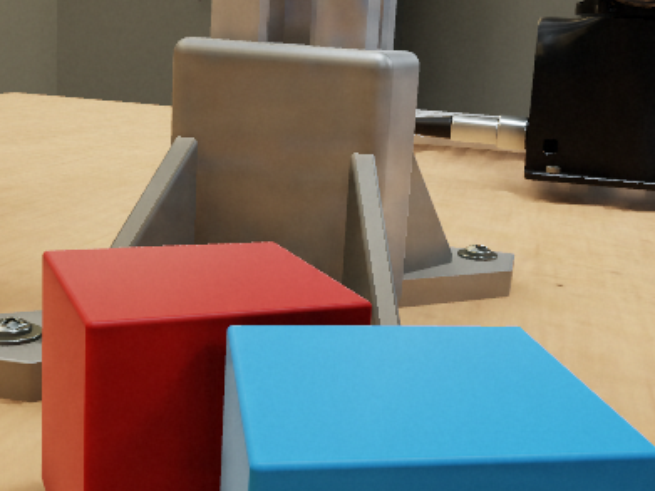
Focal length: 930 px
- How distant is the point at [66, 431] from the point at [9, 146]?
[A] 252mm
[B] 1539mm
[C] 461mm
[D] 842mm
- [C] 461mm
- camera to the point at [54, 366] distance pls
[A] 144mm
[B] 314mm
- [A] 144mm
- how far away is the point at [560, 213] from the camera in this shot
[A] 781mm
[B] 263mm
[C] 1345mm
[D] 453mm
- [D] 453mm
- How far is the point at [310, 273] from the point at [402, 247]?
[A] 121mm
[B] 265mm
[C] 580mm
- [A] 121mm
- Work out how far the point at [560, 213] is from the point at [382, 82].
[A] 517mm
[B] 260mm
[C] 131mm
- [B] 260mm
